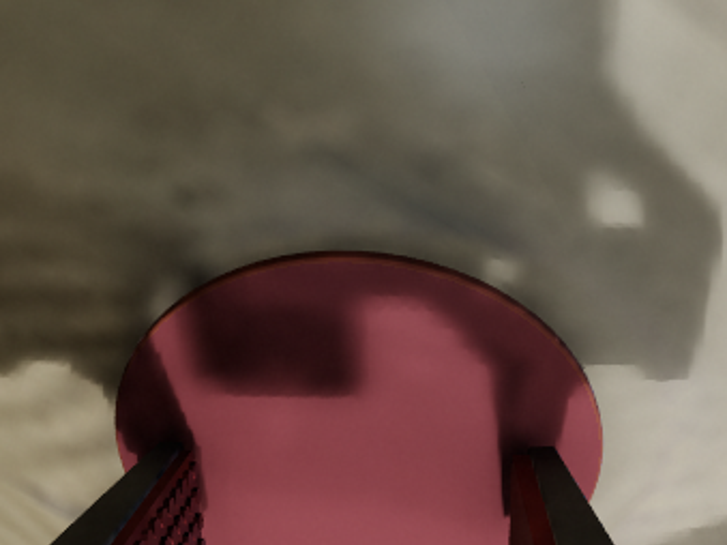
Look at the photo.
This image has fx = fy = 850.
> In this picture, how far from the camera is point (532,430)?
~14.3 cm.
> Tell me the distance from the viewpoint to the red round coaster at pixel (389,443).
~14.6 cm.
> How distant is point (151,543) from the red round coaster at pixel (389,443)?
~4.6 cm.
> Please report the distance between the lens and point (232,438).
~14.8 cm.
